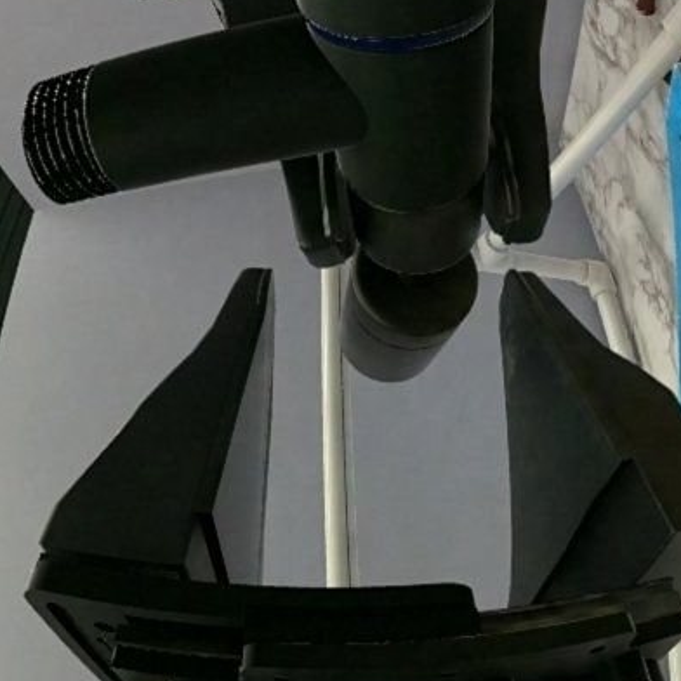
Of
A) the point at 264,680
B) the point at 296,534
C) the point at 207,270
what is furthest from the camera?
the point at 207,270

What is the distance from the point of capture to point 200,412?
89 millimetres

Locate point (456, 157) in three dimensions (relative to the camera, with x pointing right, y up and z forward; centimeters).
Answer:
(1.6, 2.4, 7.1)

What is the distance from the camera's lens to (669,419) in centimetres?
8.6

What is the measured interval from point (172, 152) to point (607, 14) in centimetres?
65.1

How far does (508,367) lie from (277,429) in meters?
0.570

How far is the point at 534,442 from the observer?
11.6 cm

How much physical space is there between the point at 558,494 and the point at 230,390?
0.218ft

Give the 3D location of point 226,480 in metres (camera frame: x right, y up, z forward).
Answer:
(-0.017, -0.022, 0.082)

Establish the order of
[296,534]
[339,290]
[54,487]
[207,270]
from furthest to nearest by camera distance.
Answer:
1. [207,270]
2. [54,487]
3. [296,534]
4. [339,290]

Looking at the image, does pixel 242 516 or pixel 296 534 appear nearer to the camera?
pixel 242 516

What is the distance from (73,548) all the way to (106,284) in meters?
0.816

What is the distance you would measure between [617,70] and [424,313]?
1.954 ft

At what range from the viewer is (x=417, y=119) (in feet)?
0.208

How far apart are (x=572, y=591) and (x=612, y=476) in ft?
0.103

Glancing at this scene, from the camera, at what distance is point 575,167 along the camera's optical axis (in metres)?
0.467

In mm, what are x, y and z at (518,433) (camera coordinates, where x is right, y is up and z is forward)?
(41, -23, 125)

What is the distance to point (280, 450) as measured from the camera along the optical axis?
0.668 metres

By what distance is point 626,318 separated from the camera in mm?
644

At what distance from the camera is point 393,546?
601 mm

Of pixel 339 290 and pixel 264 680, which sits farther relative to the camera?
pixel 339 290

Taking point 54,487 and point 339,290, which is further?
point 54,487

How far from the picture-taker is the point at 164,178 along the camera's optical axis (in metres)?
0.072
